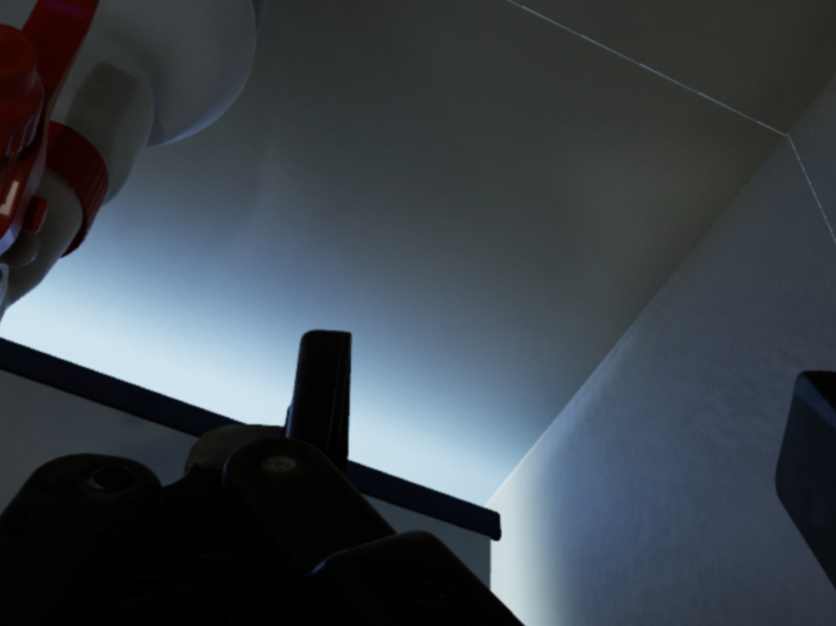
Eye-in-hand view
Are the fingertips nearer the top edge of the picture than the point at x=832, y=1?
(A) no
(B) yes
A
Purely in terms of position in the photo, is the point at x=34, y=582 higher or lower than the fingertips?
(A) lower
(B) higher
A
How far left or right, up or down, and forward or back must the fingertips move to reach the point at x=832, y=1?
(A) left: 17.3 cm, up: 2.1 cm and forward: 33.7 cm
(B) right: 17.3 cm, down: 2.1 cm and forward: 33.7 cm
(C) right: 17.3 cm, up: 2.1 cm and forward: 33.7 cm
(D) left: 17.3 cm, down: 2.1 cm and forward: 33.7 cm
C
